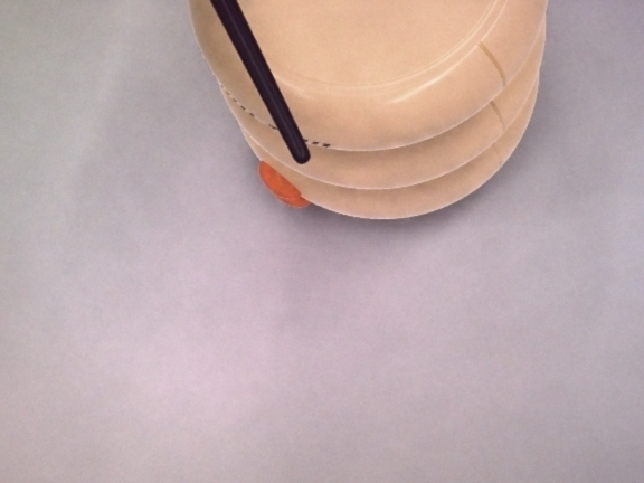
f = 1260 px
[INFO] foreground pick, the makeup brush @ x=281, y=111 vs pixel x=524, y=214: makeup brush @ x=281, y=111
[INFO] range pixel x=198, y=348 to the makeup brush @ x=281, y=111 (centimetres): 14.0
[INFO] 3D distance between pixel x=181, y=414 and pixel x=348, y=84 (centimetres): 13.8
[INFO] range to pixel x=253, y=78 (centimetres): 30.6
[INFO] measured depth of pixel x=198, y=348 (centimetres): 42.1
